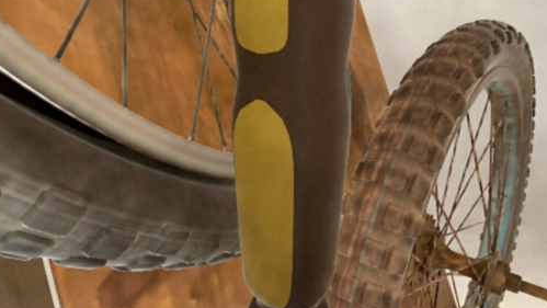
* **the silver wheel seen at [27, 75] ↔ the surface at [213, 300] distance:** 22.6 centimeters.
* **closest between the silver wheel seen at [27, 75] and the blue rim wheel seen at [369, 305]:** The silver wheel.
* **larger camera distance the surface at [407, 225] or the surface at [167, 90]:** The surface at [167, 90].
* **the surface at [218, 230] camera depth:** 13.9 centimeters.
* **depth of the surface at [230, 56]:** 33.5 centimeters.
